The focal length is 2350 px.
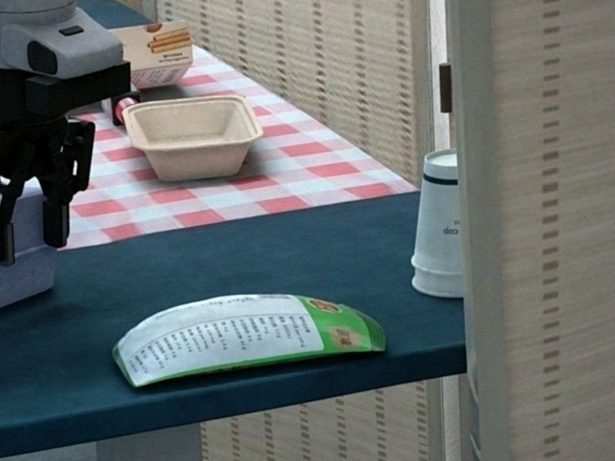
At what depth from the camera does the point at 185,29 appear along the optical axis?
2.58m

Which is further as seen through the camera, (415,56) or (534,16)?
(415,56)

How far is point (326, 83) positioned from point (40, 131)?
968mm

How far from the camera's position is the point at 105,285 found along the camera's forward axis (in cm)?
200.4

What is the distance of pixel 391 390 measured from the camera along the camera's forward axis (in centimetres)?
289.6

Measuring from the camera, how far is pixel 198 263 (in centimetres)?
204.6

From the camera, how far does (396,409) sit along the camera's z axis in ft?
9.51

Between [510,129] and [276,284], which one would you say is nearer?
[510,129]

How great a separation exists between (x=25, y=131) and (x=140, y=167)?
45.4 centimetres

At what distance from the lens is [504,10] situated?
1.65 metres

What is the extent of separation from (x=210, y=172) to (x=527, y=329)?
61.9 cm

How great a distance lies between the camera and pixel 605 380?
1.78 meters

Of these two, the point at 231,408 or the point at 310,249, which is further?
the point at 310,249

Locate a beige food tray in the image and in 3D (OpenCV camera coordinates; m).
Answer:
(156, 129), at (-0.155, -0.104, 2.415)

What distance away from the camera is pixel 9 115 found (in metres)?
1.86

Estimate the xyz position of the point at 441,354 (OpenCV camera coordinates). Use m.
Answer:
(0.104, 0.097, 1.824)

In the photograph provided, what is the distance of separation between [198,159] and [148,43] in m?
0.32

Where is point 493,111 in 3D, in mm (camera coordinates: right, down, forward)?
(132, -84, 1664)
